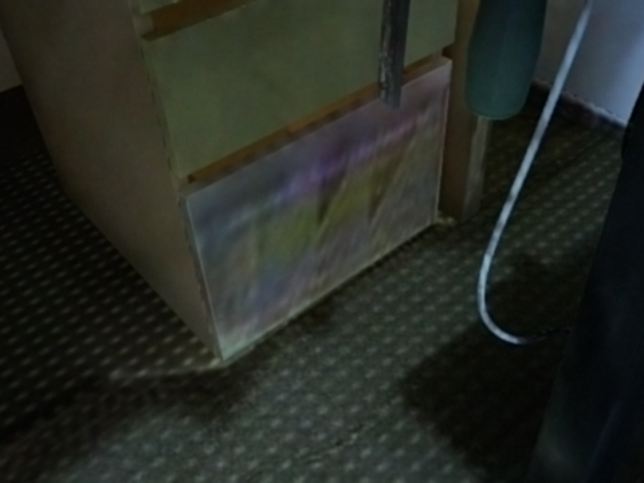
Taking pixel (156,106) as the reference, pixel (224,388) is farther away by 23cm.
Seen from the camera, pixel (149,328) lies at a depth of 96cm.
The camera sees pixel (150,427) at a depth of 84cm.
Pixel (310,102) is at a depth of 75cm.
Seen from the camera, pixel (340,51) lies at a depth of 74cm.
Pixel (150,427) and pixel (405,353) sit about 34cm from each other.
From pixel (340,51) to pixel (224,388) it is 44cm.
